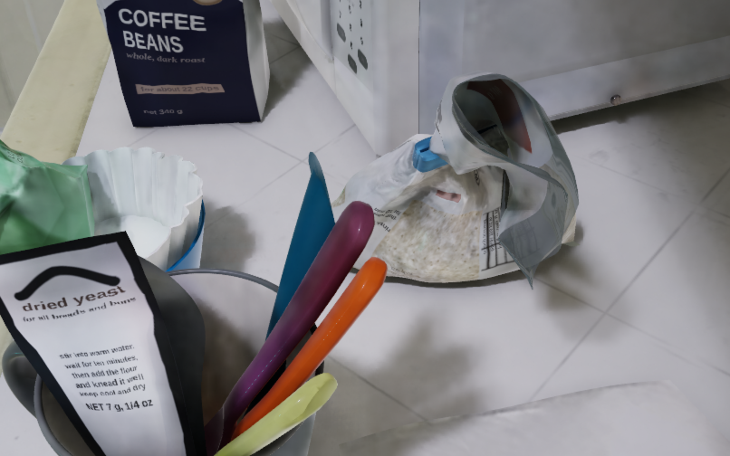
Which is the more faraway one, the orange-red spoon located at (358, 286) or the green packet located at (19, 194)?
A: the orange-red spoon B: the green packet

B

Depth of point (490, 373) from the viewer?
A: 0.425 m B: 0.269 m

A

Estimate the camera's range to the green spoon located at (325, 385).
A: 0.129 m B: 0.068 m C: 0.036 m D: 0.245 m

D

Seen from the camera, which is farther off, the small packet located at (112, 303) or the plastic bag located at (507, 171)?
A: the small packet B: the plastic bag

B

